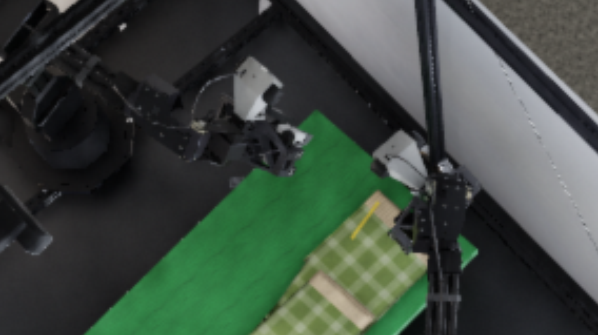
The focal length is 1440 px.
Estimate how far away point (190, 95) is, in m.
2.472
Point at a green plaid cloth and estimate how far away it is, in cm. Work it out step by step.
Position in the image: (363, 272)
Endpoints: (304, 259), (370, 326)
Size in the image = sqrt((370 - 304)**2 + (326 - 259)**2) = 94 px
True size ~ 15.5 cm
Distance from the camera = focal length * true size / size in the image = 1440 * 15.5 / 94 = 237.4 cm
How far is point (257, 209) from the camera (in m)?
2.324
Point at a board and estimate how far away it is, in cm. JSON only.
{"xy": [188, 321], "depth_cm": 227.8}
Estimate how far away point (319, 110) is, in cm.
245.0
